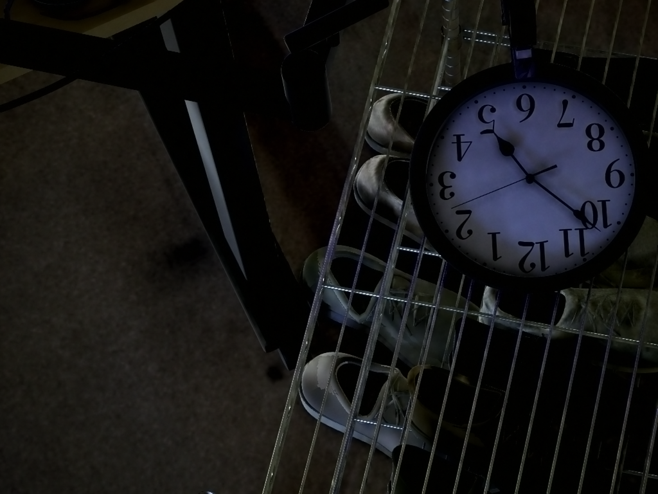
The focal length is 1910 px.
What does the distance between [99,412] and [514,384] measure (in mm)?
591

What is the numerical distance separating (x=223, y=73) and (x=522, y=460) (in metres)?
0.860

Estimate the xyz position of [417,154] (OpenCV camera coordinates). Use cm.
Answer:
(9.2, -9.5, 198.2)

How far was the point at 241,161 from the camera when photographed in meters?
2.279

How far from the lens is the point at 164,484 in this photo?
253.2cm

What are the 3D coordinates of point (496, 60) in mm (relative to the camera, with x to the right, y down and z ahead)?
(182, -203, 2083)

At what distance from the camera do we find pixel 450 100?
199.5cm

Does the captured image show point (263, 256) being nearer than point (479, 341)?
No

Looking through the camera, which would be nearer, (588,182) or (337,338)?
(588,182)

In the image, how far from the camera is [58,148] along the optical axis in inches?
108.22

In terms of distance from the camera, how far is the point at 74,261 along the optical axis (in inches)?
105.30

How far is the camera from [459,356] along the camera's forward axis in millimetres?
2334

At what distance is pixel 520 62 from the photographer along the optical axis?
6.501 feet

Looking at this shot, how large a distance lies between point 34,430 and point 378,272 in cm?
51.0

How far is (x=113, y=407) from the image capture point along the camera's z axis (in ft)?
8.471

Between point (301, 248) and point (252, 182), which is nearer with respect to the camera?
point (252, 182)

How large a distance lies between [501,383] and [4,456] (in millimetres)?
695

